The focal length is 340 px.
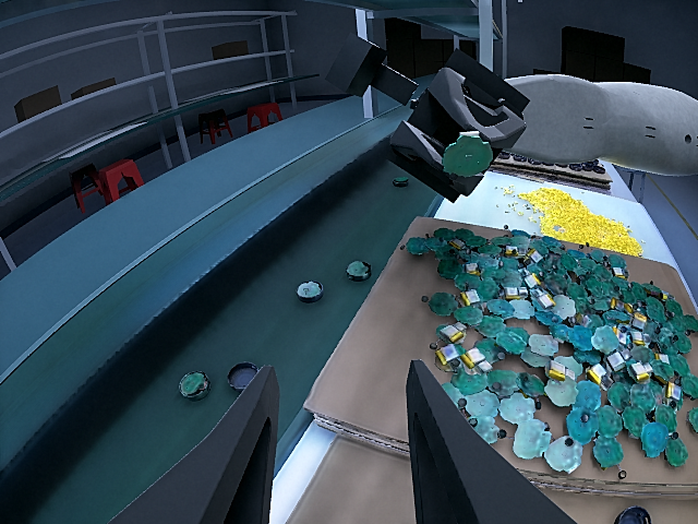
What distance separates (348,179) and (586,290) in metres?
0.49

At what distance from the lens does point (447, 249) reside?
13.61 inches

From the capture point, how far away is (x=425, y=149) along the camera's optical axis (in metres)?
0.17

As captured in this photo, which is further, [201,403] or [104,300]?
[104,300]

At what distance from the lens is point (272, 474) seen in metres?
0.09

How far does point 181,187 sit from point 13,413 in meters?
0.63

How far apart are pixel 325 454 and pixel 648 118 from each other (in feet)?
1.39

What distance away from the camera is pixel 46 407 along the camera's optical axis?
24.3cm

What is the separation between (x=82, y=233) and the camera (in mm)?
606

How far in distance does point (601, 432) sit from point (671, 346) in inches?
5.21

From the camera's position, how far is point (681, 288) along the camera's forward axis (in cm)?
25.9

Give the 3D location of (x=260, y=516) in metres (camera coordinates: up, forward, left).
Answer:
(-0.069, 0.072, 0.024)

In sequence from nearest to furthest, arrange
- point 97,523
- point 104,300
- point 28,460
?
point 97,523
point 28,460
point 104,300

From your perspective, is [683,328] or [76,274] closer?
[683,328]

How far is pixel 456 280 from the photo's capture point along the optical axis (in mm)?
309

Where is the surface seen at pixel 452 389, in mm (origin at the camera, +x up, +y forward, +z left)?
(-87, 214, -71)

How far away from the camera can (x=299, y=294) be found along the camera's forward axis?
0.37 meters
